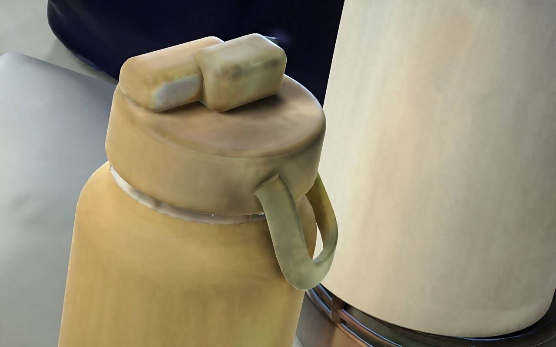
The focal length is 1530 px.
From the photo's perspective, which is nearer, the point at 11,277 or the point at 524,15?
the point at 524,15

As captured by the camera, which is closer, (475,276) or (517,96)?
(517,96)

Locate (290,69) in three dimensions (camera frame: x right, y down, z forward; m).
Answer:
(0.008, -0.063, 0.930)

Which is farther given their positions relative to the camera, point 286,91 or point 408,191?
point 408,191

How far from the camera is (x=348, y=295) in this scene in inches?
30.92

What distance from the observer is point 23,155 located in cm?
92.1

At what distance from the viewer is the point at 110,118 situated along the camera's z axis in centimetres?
55.1

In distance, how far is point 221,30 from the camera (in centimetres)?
93.4

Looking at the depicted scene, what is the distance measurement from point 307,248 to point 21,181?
367mm

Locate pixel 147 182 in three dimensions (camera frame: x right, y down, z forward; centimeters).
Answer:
(-4.5, 0.3, 53.4)

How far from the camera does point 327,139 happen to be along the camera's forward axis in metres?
0.777

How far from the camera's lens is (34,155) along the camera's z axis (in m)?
0.924

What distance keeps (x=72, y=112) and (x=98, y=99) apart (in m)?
0.027

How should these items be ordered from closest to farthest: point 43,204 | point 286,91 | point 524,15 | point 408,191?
point 286,91 < point 524,15 < point 408,191 < point 43,204

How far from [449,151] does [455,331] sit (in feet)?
0.344

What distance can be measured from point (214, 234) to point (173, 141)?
0.129 ft

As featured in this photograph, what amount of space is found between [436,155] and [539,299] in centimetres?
11.8

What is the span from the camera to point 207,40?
1.837 ft

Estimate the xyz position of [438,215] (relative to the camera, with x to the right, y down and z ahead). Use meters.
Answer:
(0.078, 0.020, 0.746)

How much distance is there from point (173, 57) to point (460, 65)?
0.667ft

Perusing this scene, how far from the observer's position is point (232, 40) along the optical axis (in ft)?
1.822

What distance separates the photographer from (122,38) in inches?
39.18

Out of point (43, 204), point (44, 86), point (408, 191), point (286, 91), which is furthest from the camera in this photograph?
point (44, 86)
